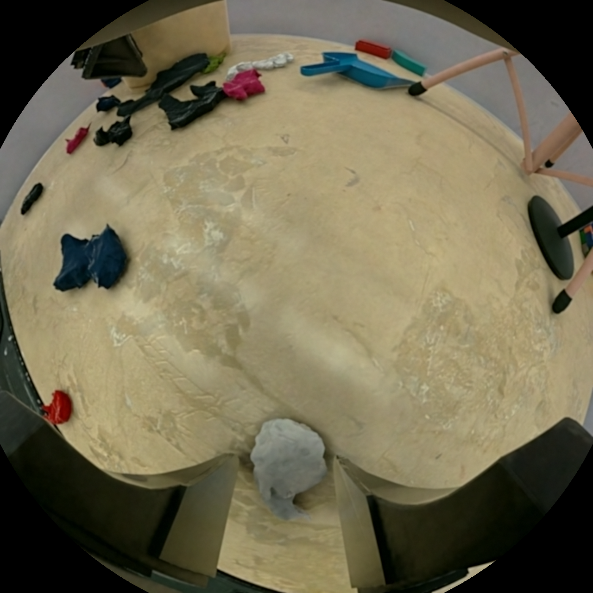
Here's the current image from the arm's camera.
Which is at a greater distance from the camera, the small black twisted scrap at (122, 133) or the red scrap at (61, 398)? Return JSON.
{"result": "small black twisted scrap"}
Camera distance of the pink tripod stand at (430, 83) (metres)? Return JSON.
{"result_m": 0.155}
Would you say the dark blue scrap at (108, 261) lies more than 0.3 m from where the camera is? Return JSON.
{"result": false}
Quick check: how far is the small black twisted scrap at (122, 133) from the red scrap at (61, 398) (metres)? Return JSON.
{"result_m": 0.275}
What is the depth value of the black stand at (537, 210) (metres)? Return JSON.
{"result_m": 0.142}
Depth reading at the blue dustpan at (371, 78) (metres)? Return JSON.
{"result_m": 0.172}
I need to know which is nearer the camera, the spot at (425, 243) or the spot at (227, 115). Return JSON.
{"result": "spot at (425, 243)"}
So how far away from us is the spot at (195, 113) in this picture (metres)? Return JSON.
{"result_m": 0.162}
